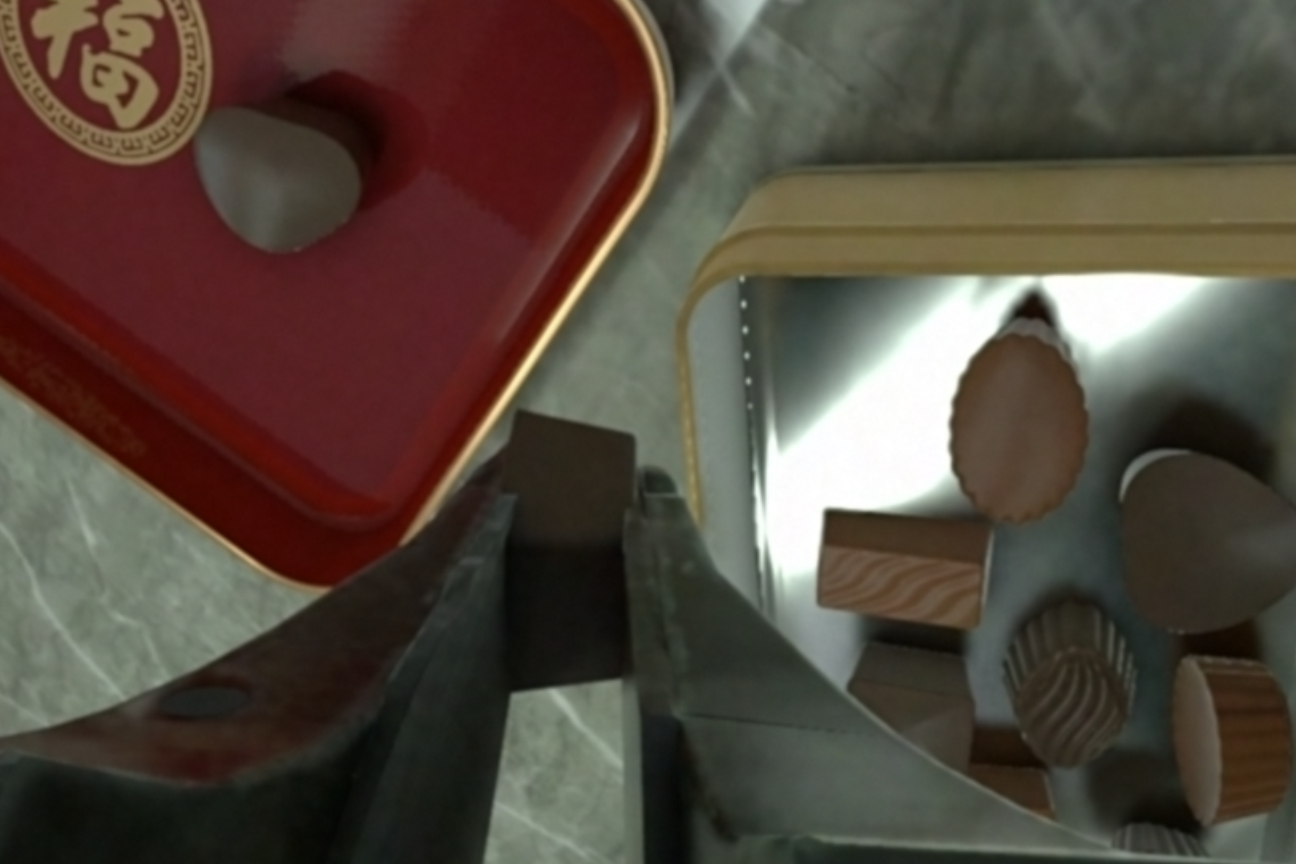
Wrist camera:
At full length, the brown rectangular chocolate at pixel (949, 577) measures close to 3.3cm.
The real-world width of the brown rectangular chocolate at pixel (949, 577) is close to 2.1cm.
